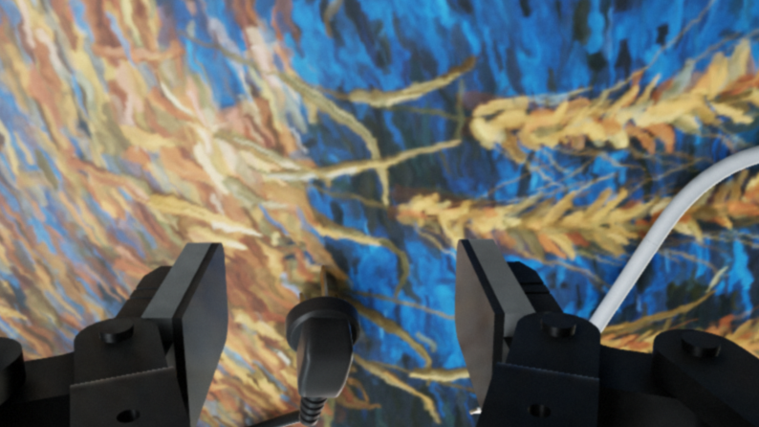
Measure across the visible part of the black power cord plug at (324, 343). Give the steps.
Physical size ~ 2.9 cm
Edges: (292, 349), (358, 338)
Size in pixels = sqrt((358 - 292)**2 + (349 - 338)**2) = 67 px
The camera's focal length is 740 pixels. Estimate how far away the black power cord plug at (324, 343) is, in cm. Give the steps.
Depth = focal length * physical size / size in pixels = 740 * 2.9 / 67 = 32.0 cm
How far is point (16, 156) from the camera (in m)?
0.308
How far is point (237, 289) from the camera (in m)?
0.338
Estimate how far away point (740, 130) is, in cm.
30.0
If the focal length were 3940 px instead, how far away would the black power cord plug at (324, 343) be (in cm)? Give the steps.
Depth = focal length * physical size / size in pixels = 3940 * 2.9 / 67 = 170.5 cm
